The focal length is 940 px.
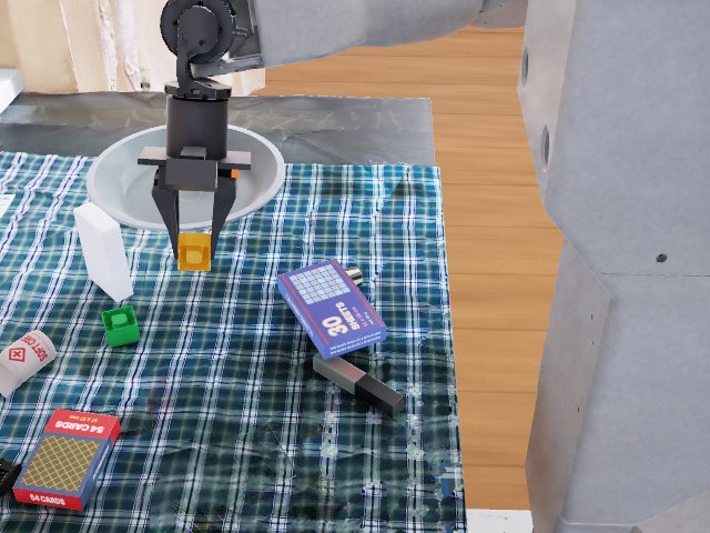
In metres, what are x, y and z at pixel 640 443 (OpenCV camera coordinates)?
(0.236, 0.146, 0.778)

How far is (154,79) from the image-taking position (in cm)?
166.0

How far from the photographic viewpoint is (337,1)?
2.914 feet

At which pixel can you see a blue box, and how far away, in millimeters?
(312,297), 939 millimeters

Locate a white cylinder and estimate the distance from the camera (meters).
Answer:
[18, 364], 0.877 meters

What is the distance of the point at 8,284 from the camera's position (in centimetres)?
101.0

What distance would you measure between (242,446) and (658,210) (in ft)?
1.367

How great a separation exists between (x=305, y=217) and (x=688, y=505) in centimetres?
70.4

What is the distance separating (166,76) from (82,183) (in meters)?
0.516

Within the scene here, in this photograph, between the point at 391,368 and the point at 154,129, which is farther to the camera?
the point at 154,129

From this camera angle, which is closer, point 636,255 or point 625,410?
point 636,255

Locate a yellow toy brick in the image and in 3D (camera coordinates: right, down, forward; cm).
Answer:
[191,259], at (-15.9, -0.7, 91.1)

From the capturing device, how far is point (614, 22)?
0.550 m

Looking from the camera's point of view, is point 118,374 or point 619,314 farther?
point 118,374

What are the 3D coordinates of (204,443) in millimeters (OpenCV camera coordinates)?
(-134, 158, 839)

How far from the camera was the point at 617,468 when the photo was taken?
798mm

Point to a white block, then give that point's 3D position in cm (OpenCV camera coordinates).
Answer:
(111,261), at (-24.8, -0.5, 95.9)

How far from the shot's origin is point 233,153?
0.911 metres

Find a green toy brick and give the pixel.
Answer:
(117, 324)

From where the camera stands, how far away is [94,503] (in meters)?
0.789

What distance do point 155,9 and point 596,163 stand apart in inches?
43.42

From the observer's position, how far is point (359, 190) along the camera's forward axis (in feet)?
3.798
